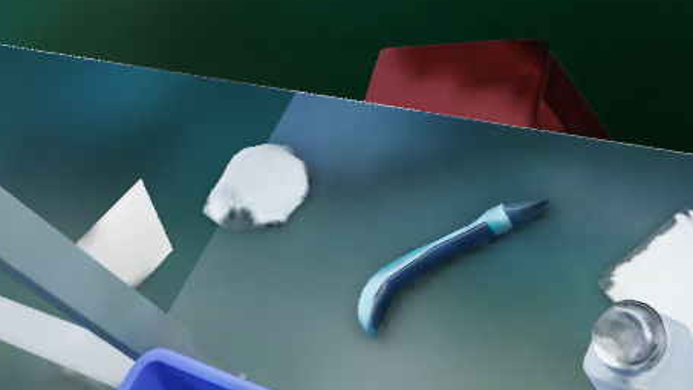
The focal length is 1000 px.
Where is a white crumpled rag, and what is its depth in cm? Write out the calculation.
Position in the image: (244, 207)
Opposite edges: (226, 227), (294, 151)
Size in the image = √((294 − 226)² + (227 − 151)²) = 102 px
Actual size ≈ 10.3 cm
Distance from the camera = focal length × actual size / size in the image = 1000 × 10.3 / 102 = 101.0 cm
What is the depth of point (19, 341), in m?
1.019
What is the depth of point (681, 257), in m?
0.810
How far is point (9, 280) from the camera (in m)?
1.083
